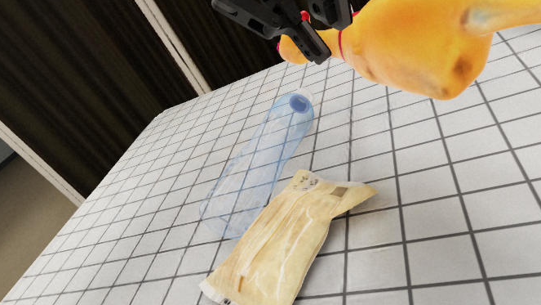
[request] Work out how far the surface at (55, 27) is from the camera's viewpoint. (in cm)
[reply] Approximately 96 cm
[request] Depth of the clear blue plastic bottle at (287, 125) from the viewer, in cm?
[reply] Approximately 41 cm
[request] Looking at this photo, what's the depth of the surface at (410, 83), in cm?
[reply] Approximately 20 cm
[request] Check whether the tan snack bag at (291, 239) lies at a greater depth than the surface at (533, 278). Yes or no?
[reply] Yes
[request] Hey, which is nearer the camera, the surface at (473, 163) or the surface at (456, 123)?
[reply] The surface at (473, 163)
[request] What distance separates the surface at (228, 30) from the camera, in cm?
[reply] Approximately 109 cm
[request] How far does the camera sit from the surface at (325, 77), in cm?
[reply] Approximately 58 cm
[request] How distant is the clear blue plastic bottle at (287, 125) from the tan snack bag at (291, 239), in cm?
[reply] Approximately 16 cm
